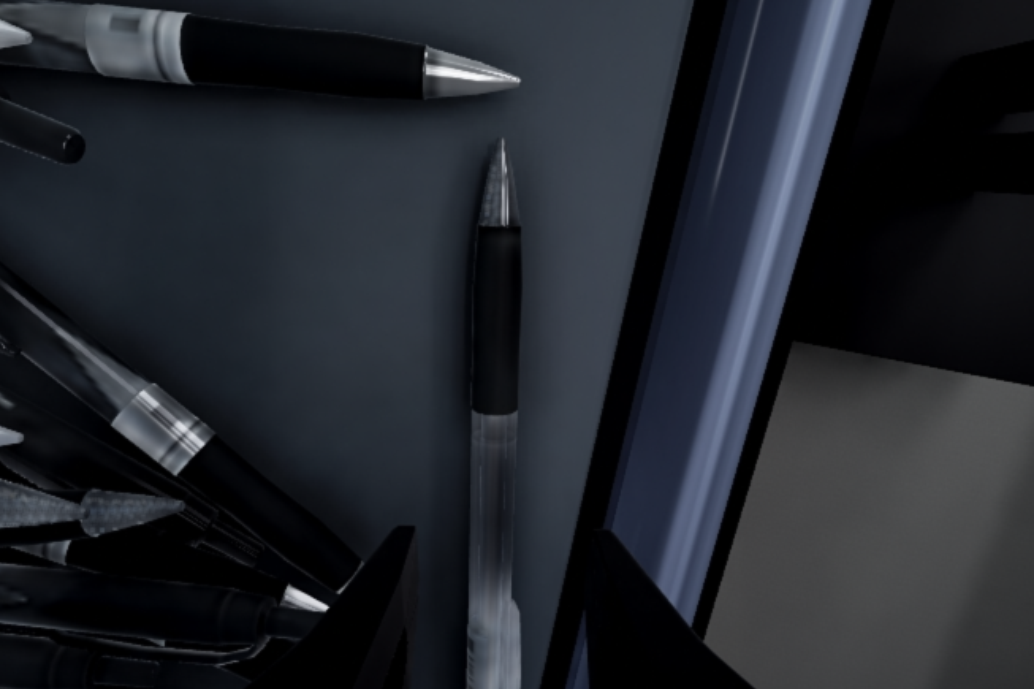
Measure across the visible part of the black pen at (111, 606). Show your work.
True size ≈ 1.3 cm
Endpoints: (106, 653), (115, 575)
Apparent size = √((115 - 106)² + (653 - 575)²) = 79 px
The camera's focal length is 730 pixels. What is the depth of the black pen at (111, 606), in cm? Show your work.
Depth = focal length × true size / apparent size = 730 × 1.3 / 79 = 12.0 cm
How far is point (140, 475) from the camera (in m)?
0.143
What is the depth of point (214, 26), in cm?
11.8
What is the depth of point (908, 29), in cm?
87.0
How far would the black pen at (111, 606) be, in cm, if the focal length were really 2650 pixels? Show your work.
Depth = focal length × true size / apparent size = 2650 × 1.3 / 79 = 43.6 cm
